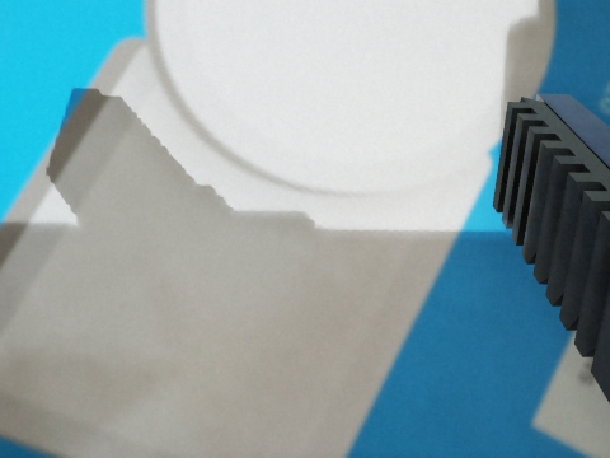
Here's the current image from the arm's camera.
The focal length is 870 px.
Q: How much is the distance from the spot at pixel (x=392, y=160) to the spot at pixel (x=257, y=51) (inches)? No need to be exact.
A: 1 inch or so.
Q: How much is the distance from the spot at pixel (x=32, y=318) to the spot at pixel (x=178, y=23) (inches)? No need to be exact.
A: 2 inches or so.
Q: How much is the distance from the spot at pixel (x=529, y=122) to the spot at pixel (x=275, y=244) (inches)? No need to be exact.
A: 2 inches or so.
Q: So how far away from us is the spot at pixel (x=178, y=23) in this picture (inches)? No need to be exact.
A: The depth is 5 inches.
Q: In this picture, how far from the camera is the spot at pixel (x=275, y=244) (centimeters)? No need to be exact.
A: Approximately 12 centimeters.
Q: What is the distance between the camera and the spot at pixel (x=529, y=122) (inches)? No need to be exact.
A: 3 inches from the camera.
